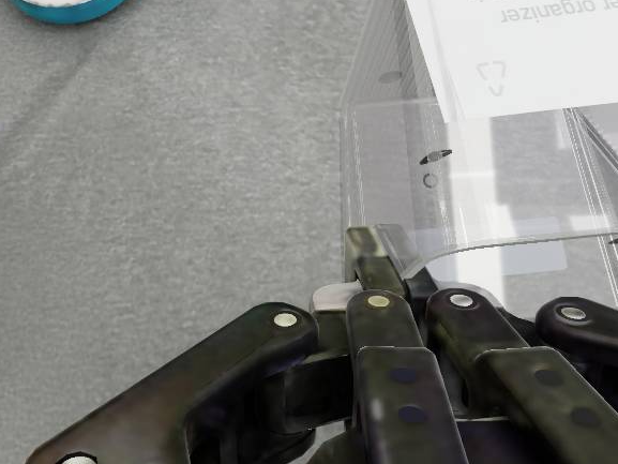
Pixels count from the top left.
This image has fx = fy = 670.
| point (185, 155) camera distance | 319 millimetres |
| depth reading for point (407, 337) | 117 millimetres |
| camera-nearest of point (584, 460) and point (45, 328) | Point (584, 460) |
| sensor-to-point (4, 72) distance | 329 millimetres |
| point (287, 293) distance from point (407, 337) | 185 millimetres |
